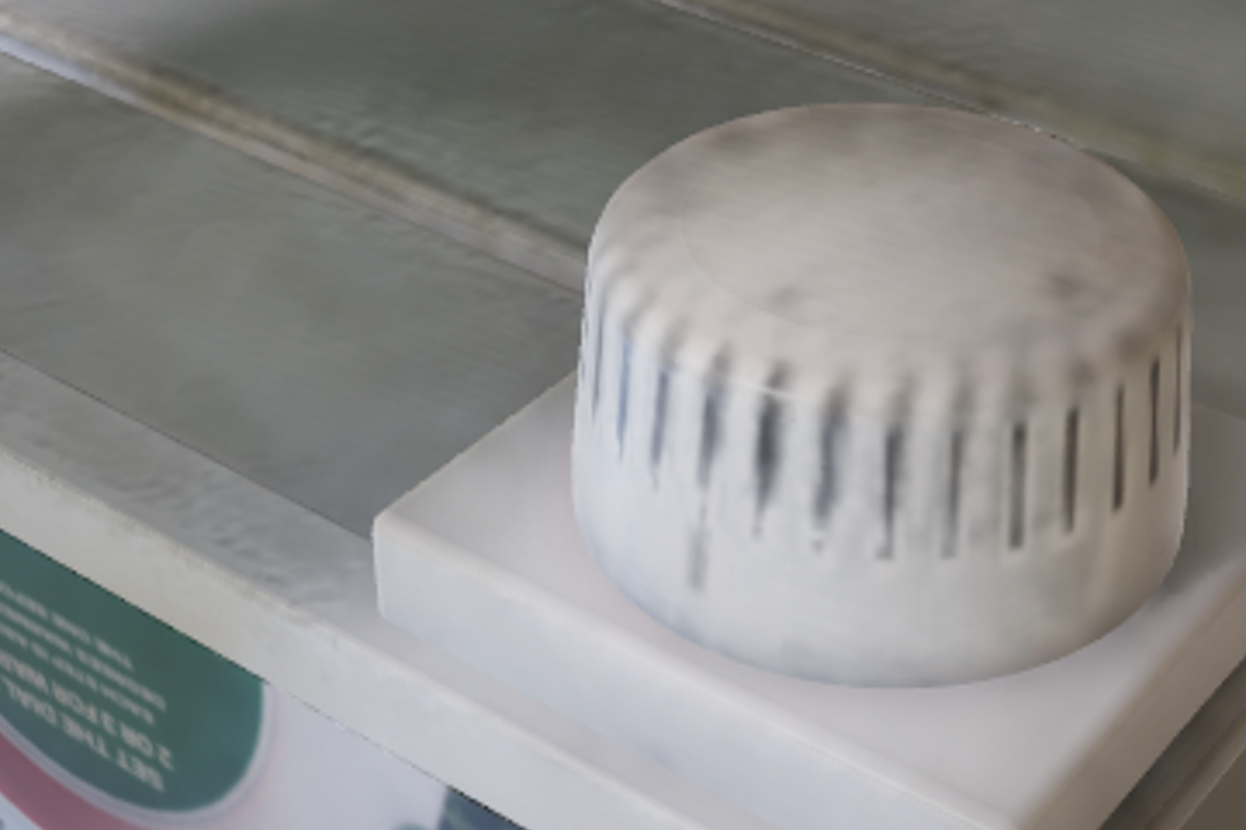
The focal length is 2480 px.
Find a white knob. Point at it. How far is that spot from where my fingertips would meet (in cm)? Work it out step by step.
Where the fingertips would meet: pixel (543, 655), depth ≈ 13.4 cm
White knob: pixel (860, 302), depth ≈ 23.4 cm
Forward = object depth - fingertip depth = 23.4 - 13.4 = 10.0 cm
Right of the fingertips ≈ 2.3 cm
Down from the fingertips ≈ -1.7 cm
Total distance = √(forward² + right² + down²) = √(10.0² + 2.3² + (-1.7)²) = 10.4 cm
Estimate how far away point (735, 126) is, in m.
0.265
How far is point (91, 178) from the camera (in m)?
0.344
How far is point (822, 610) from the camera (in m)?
0.233
